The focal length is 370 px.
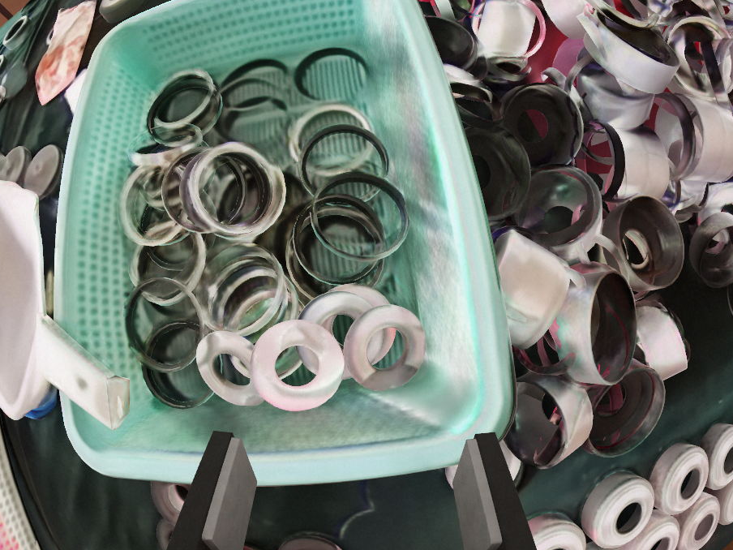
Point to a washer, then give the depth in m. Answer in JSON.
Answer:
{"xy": [357, 368], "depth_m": 0.227}

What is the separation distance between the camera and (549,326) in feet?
0.64

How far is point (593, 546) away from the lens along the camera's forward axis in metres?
0.21

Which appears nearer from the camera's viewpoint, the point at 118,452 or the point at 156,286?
the point at 118,452

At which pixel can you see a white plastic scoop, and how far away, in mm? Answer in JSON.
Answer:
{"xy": [14, 290], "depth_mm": 256}

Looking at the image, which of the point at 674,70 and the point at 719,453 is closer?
the point at 674,70

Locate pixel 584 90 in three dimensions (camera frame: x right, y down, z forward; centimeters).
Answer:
(16.5, -14.1, 21.9)

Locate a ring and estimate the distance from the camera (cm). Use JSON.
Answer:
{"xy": [164, 229], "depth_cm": 25.4}

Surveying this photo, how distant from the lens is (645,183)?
215 mm

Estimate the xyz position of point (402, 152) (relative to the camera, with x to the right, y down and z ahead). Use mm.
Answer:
(25, -86, 245)

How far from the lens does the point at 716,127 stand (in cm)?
16.1

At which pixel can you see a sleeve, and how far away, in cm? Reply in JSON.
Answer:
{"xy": [687, 461], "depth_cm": 20.2}

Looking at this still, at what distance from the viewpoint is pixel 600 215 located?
0.21 meters

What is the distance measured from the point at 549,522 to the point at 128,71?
1.718ft

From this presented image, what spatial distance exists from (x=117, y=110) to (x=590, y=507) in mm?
517

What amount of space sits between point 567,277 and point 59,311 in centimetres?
32.6

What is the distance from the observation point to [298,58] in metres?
0.29

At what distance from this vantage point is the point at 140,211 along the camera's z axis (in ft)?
0.87

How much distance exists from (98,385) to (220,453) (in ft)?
0.35

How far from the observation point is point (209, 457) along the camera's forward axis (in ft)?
0.30
